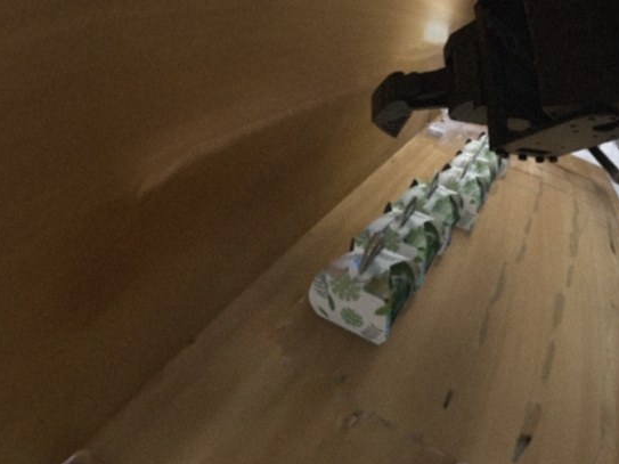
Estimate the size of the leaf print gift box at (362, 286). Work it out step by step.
Physical span: about 7.4 cm
Endpoints: (340, 325), (386, 248)
Span in pixels = sqrt((386 - 340)^2 + (325 - 248)^2) = 90 px
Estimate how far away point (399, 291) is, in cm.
27.0
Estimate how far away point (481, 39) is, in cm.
15.5
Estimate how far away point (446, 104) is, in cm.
22.1
